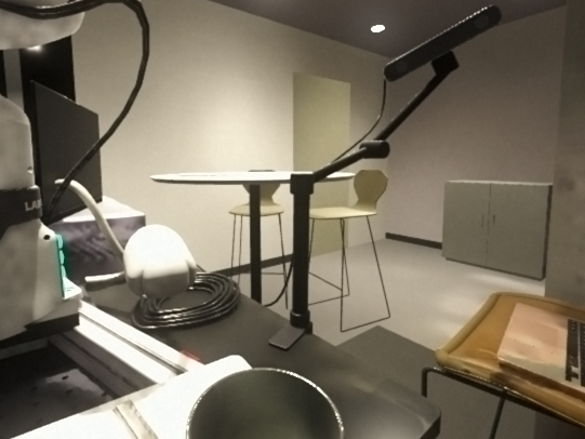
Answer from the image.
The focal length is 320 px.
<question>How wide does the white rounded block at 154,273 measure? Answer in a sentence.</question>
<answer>The white rounded block at 154,273 measures 11.6 cm across.</answer>
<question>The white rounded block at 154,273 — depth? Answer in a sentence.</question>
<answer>From the lens, the white rounded block at 154,273 is about 47.4 cm away.</answer>
